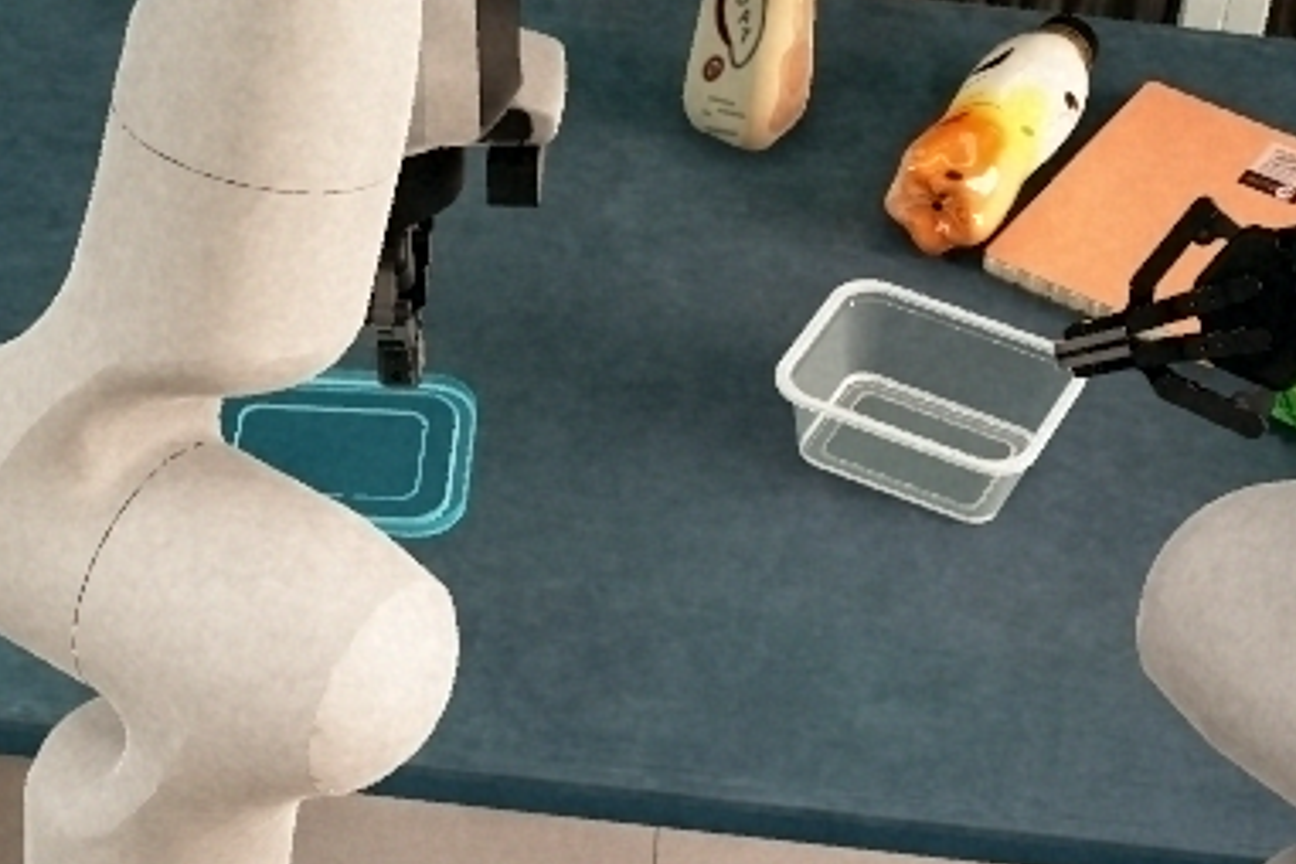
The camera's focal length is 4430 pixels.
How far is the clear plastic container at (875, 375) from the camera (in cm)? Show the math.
Actual span ~ 14.4 cm
Edges: (789, 350), (1043, 444)
Apparent span = sqrt((1043 - 789)**2 + (444 - 350)**2) = 271 px
Depth = focal length * actual span / apparent span = 4430 * 14.4 / 271 = 235.4 cm
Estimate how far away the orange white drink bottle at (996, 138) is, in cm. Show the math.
Actual span ~ 6.0 cm
Edges: (952, 104), (1036, 169)
Apparent span = sqrt((1036 - 952)**2 + (169 - 104)**2) = 106 px
Depth = focal length * actual span / apparent span = 4430 * 6.0 / 106 = 250.8 cm
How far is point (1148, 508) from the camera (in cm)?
233.8
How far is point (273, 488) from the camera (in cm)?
170.7
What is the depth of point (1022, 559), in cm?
230.0
